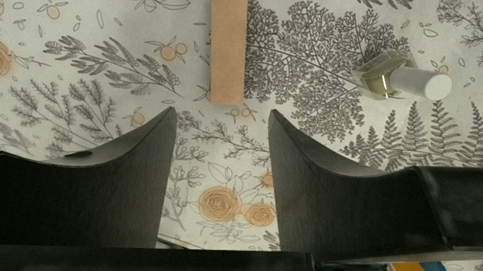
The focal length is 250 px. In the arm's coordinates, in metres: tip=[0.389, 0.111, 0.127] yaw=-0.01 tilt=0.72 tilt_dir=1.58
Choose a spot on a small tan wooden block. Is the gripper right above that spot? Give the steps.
Small tan wooden block: pixel (223, 48)
Spot straight below the gripper: (225, 88)
Gap right in the image ≈ -0.002 m
Gap up in the image ≈ 0.029 m
Image right, in the arm's axes = (cos(yaw), sin(yaw)) = (cos(-0.01), sin(-0.01)) = (1.000, -0.010)
Image up, in the arm's axes = (-sin(yaw), cos(yaw)) = (0.010, 1.000)
Move = gap right * image right + gap up * image up = -0.002 * (1.000, -0.010) + 0.029 * (0.010, 1.000) = (-0.002, 0.029) m
New position = tip + move = (0.389, 0.111) + (-0.002, 0.029) = (0.387, 0.140) m
Length of the move = sqrt((-0.002)^2 + 0.029^2) = 0.029 m
Lined up (within 0.02 m)? 0.029 >= 0.02, so no
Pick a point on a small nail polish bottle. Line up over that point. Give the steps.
Small nail polish bottle: pixel (374, 70)
Spot straight below the gripper: (225, 88)
Gap right in the image ≈ 0.105 m
Gap up in the image ≈ 0.018 m
Image right, in the arm's axes = (cos(yaw), sin(yaw)) = (cos(-0.01), sin(-0.01)) = (1.000, -0.010)
Image up, in the arm's axes = (-sin(yaw), cos(yaw)) = (0.010, 1.000)
Move = gap right * image right + gap up * image up = 0.105 * (1.000, -0.010) + 0.018 * (0.010, 1.000) = (0.105, 0.017) m
New position = tip + move = (0.389, 0.111) + (0.105, 0.017) = (0.494, 0.128) m
Length of the move = sqrt(0.105^2 + 0.017^2) = 0.106 m
Lined up to begin with (within 0.02 m)? 0.106 >= 0.02, so no
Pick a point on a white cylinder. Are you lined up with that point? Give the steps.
White cylinder: pixel (412, 78)
Spot straight below the gripper: (225, 88)
Gap right in the image ≈ 0.111 m
Gap up in the image ≈ 0.017 m
Image right, in the arm's axes = (cos(yaw), sin(yaw)) = (cos(-0.01), sin(-0.01)) = (1.000, -0.010)
Image up, in the arm's axes = (-sin(yaw), cos(yaw)) = (0.010, 1.000)
Move = gap right * image right + gap up * image up = 0.111 * (1.000, -0.010) + 0.017 * (0.010, 1.000) = (0.111, 0.016) m
New position = tip + move = (0.389, 0.111) + (0.111, 0.016) = (0.500, 0.127) m
Length of the move = sqrt(0.111^2 + 0.016^2) = 0.112 m
Lined up (within 0.02 m)? 0.112 >= 0.02, so no
